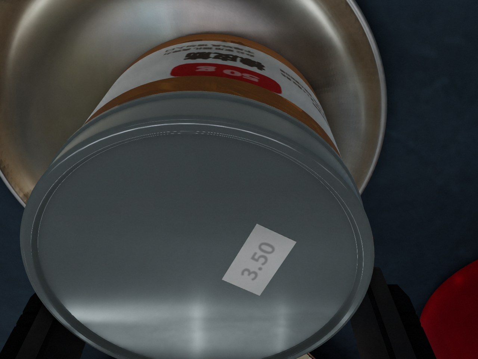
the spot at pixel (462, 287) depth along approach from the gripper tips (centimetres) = 3.3
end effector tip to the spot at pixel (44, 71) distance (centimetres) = 9.2
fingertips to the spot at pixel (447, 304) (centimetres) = 12.3
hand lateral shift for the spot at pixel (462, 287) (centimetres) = 11.0 right
